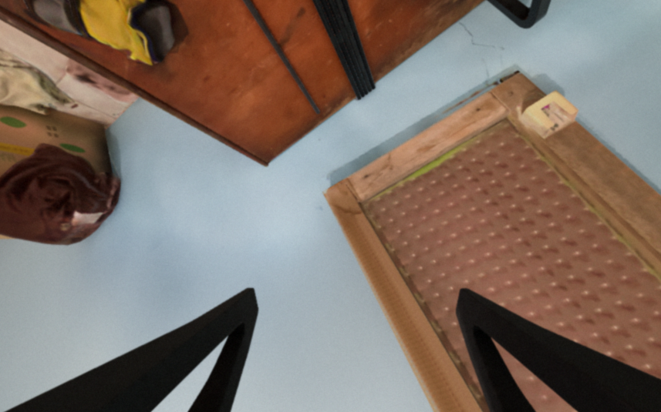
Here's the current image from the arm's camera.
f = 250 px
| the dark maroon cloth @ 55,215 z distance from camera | 90.3 cm |
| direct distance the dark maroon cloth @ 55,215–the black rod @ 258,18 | 103.4 cm |
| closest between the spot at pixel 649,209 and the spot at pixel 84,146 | the spot at pixel 649,209 |
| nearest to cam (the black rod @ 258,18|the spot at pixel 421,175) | the black rod @ 258,18 |
